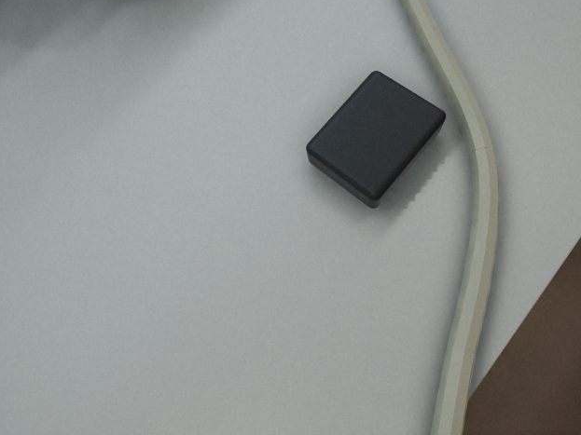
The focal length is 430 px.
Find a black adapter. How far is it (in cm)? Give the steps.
Location: (374, 139)
Endpoints: (336, 182), (411, 91)
Apparent size = sqrt((411 - 336)**2 + (182 - 91)**2) = 118 px
True size ~ 4.9 cm
Depth = focal length * true size / apparent size = 430 * 4.9 / 118 = 17.9 cm
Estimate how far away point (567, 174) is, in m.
0.173
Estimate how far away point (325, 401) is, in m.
0.155
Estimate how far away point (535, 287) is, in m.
0.160
